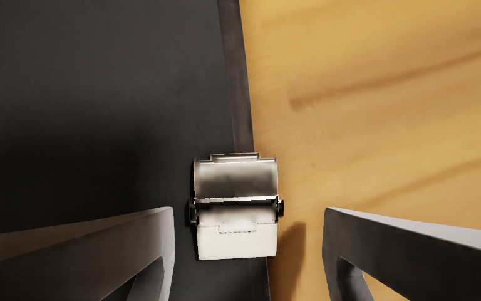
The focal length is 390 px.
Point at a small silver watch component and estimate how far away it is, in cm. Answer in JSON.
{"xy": [243, 205], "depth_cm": 10.1}
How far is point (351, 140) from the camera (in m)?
0.11
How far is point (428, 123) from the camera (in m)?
0.11
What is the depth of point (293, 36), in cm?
9.9
